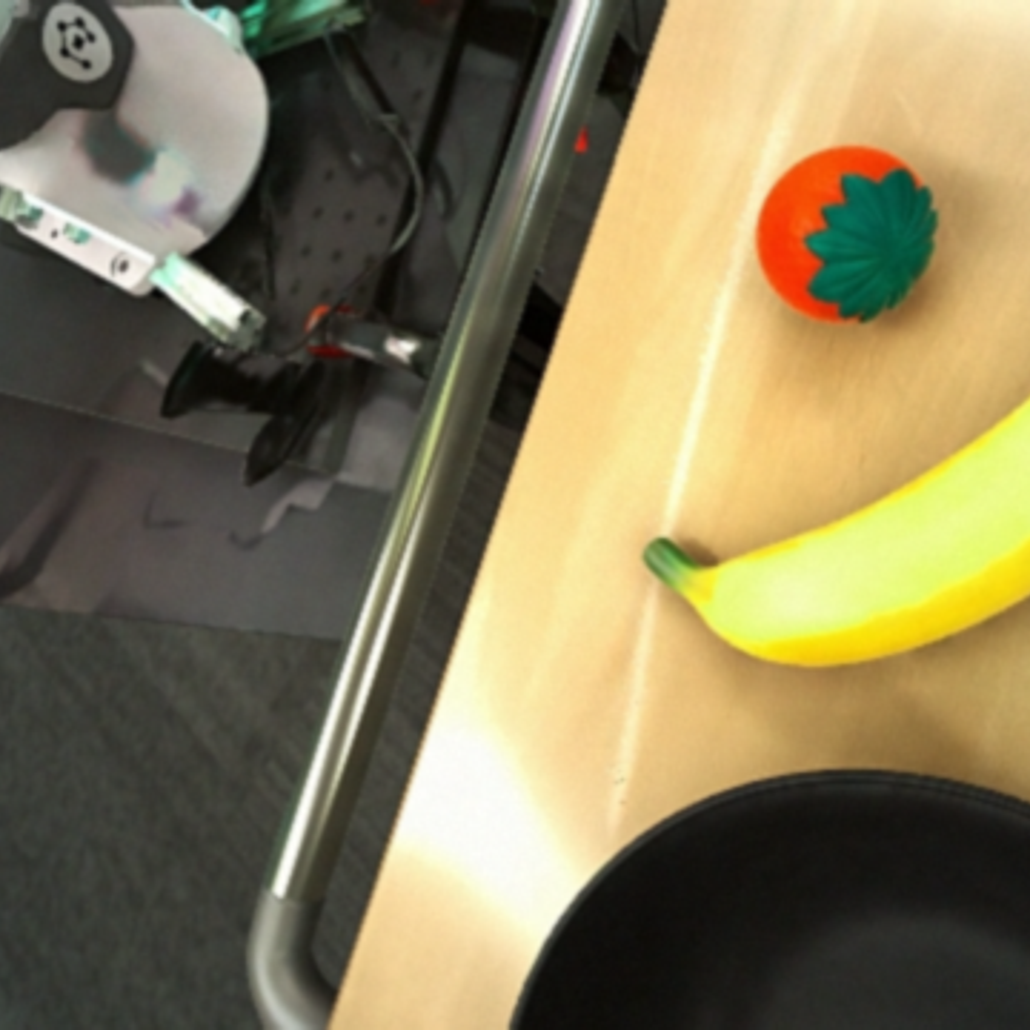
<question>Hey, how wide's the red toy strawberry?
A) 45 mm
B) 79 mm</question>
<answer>A</answer>
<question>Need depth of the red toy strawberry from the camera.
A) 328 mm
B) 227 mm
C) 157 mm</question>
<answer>B</answer>
